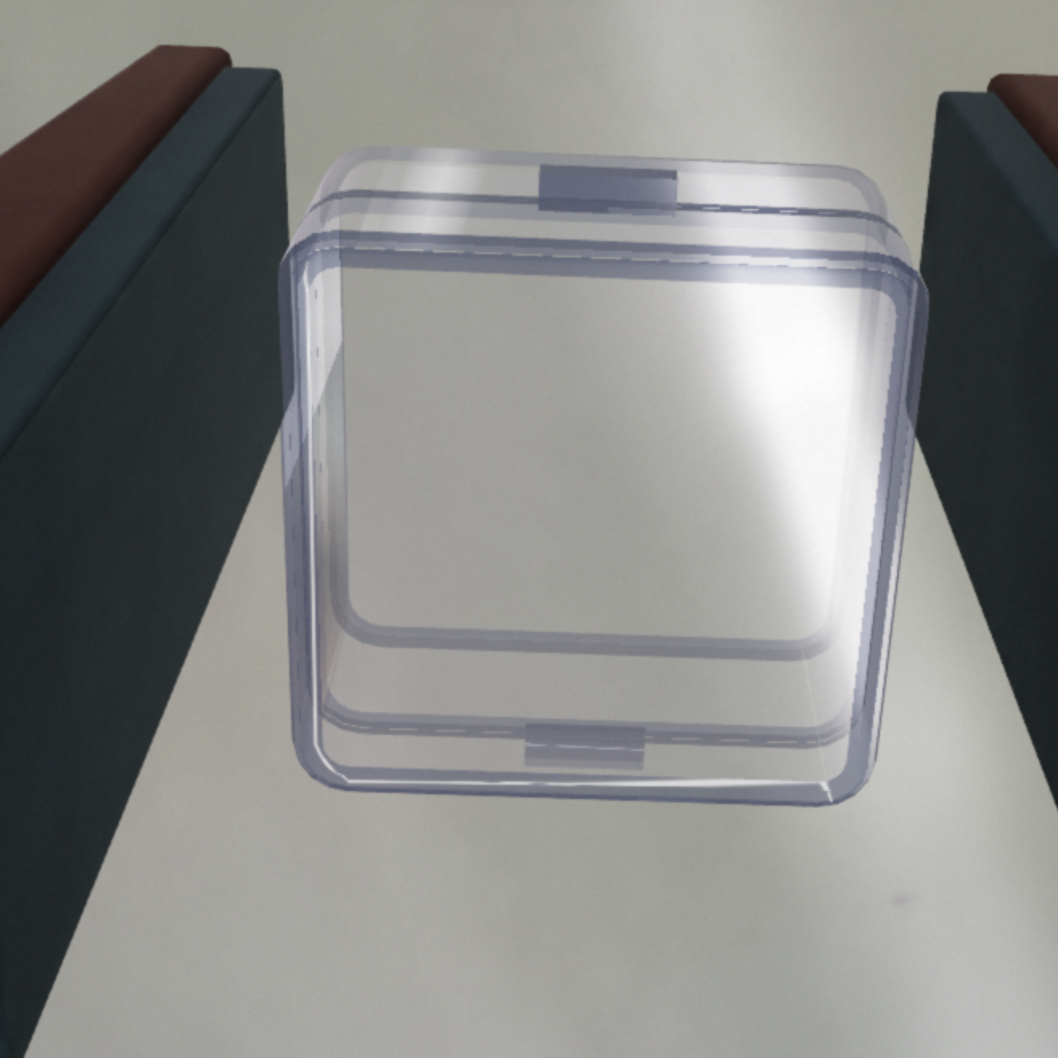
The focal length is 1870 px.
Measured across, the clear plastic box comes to 3.7 cm.
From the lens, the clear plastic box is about 11.0 cm away.
